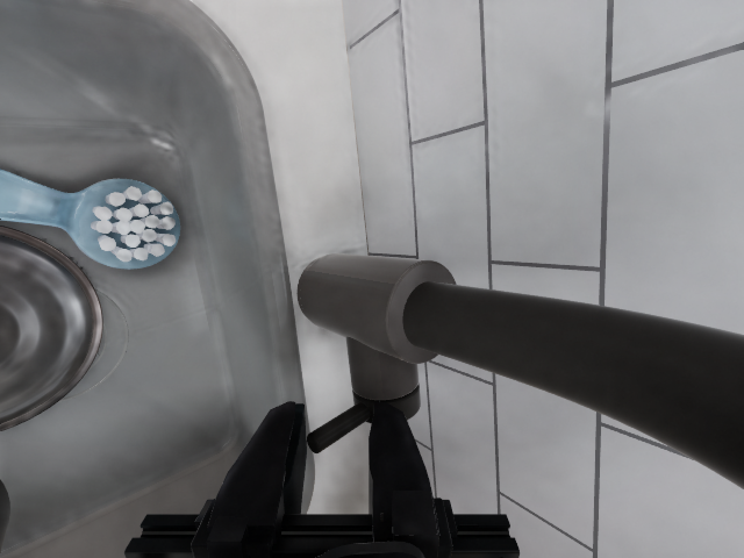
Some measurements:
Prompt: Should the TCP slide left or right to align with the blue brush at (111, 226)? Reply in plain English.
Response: Hmm, left.

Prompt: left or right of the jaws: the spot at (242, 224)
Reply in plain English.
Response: I'm going with left.

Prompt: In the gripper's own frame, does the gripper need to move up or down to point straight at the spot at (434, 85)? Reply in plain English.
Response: Shift up.

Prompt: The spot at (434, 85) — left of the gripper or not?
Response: Nope.

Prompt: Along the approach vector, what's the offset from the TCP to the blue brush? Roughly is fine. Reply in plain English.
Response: Approx. 4 cm.

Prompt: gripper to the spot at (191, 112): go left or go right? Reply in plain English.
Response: For the spot at (191, 112), it's left.

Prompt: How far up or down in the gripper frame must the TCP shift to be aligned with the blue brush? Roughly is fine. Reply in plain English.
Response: Move 7 cm up.

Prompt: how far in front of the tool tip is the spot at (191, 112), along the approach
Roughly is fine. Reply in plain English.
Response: The spot at (191, 112): 7 cm.

